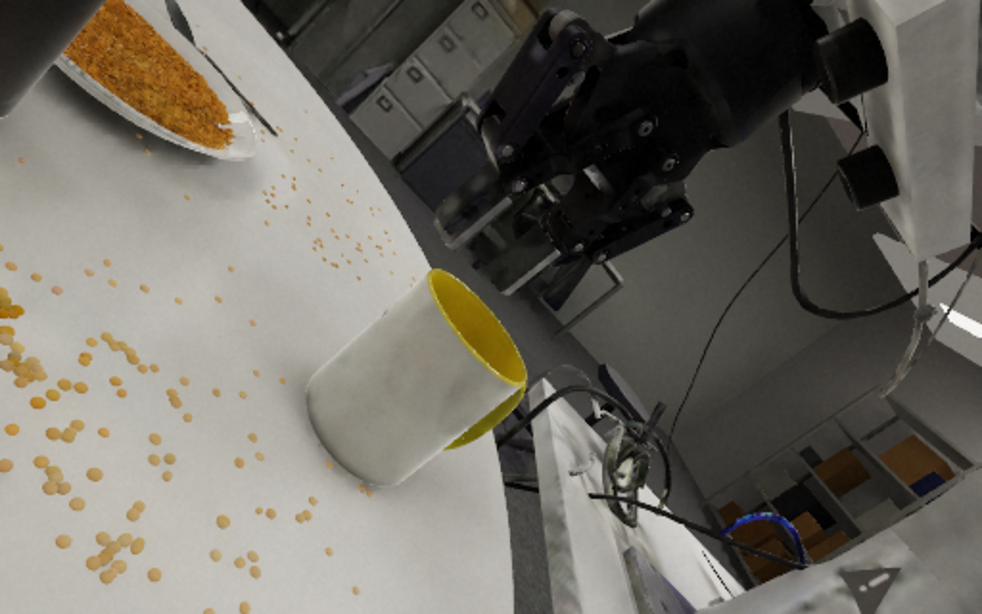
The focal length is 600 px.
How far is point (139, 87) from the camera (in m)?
0.380
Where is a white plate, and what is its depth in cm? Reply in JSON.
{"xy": [234, 110], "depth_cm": 48.0}
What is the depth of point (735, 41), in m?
0.227
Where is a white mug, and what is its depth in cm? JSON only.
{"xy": [386, 398], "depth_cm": 30.0}
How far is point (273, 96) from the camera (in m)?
0.639
